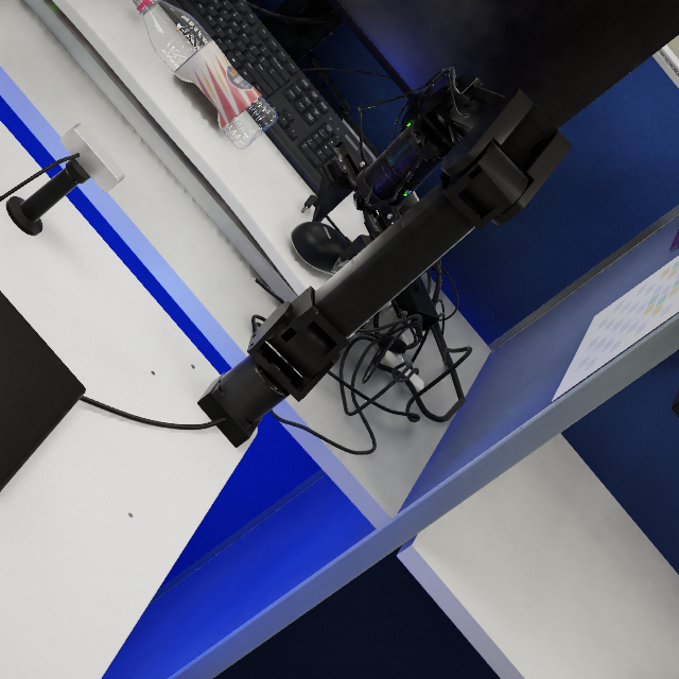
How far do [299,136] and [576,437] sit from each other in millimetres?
623

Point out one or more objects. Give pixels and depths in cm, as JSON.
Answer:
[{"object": "mouse", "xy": [315, 245], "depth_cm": 272.0}, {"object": "clear plastic bottle", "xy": [184, 36], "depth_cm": 273.9}]

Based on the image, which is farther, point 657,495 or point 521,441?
point 657,495

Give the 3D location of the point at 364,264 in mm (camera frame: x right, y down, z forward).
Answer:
(26, -79, 2416)

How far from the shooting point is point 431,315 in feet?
9.407

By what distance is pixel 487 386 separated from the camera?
9.750ft

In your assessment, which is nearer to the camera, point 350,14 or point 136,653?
point 350,14

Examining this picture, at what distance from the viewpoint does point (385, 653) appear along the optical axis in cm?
339.3

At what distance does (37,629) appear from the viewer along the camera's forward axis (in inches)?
78.27

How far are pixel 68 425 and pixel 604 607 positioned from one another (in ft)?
3.235

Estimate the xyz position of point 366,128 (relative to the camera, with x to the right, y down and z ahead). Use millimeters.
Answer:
(37, -286, 3128)

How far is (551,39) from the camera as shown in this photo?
2860 mm

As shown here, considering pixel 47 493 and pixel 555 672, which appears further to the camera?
pixel 555 672

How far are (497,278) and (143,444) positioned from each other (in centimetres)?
94.4

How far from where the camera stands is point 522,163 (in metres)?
2.420

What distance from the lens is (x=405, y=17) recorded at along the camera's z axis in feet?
9.524

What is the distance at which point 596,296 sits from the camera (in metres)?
2.965

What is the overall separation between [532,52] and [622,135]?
232mm
